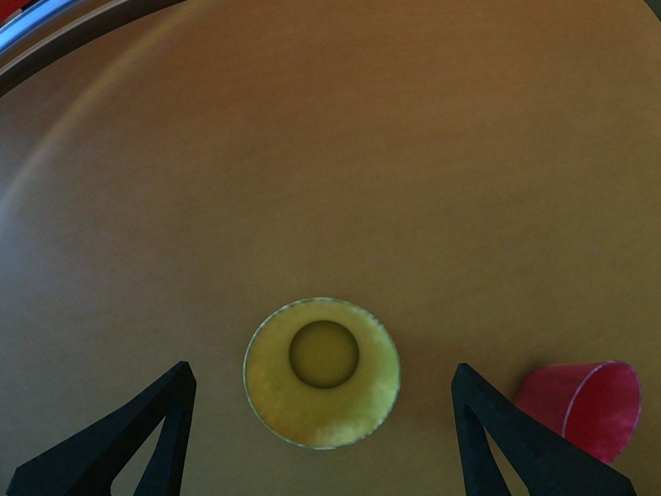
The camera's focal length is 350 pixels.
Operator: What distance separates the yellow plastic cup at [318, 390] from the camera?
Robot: about 22.6 cm
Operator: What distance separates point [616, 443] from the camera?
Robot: about 15.1 cm
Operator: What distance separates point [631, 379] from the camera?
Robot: about 15.8 cm
